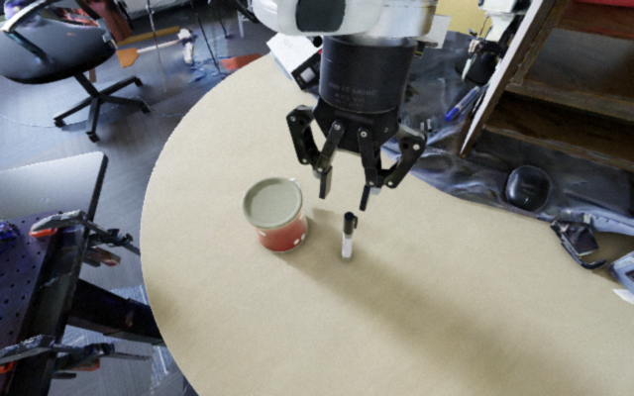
Q: Give me the depth of point <386, 157>.
A: 57.8 cm
Q: Of the black computer mouse at <534, 180> and the office chair at <34, 56>, is the latter farther from the camera?
A: Yes
Q: does point <70, 194> sit closer to the lens than the red mug at <275, 229> does
A: No
